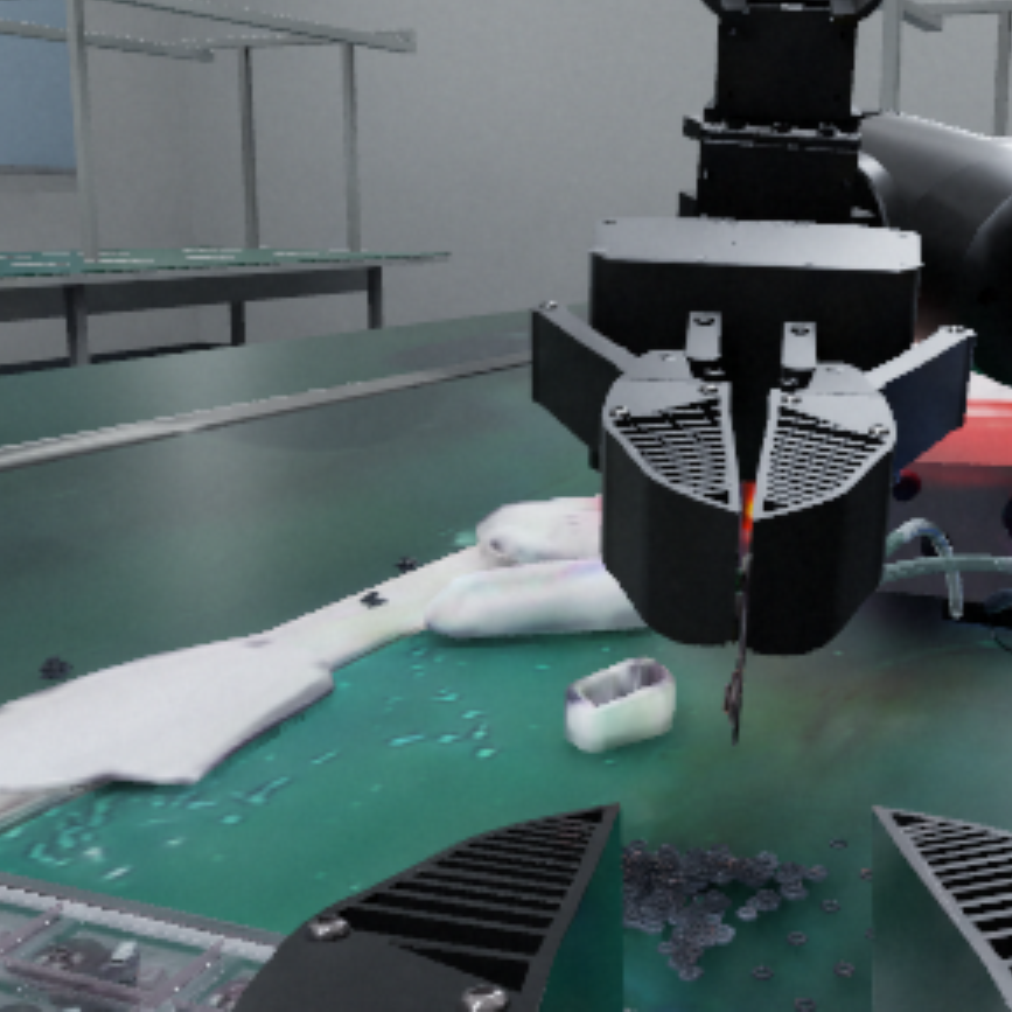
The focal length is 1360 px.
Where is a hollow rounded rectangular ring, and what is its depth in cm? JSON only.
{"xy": [611, 698], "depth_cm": 47.6}
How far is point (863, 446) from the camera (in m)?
0.239
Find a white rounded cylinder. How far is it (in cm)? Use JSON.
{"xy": [558, 604], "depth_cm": 57.4}
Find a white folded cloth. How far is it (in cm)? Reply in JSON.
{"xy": [148, 726], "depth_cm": 45.7}
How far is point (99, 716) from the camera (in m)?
0.464
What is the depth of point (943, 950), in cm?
12.1
